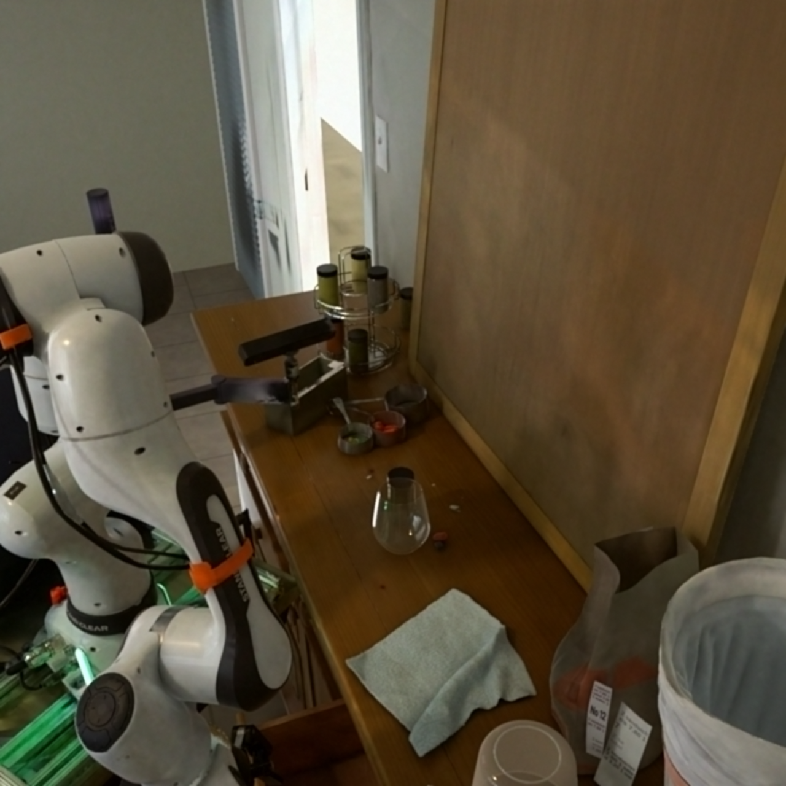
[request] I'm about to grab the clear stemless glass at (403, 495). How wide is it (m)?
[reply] 0.08 m
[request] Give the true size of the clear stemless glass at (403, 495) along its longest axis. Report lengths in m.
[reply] 0.12 m
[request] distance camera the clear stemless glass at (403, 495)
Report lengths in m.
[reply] 1.47 m
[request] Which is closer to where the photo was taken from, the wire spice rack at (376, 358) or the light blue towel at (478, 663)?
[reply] the light blue towel
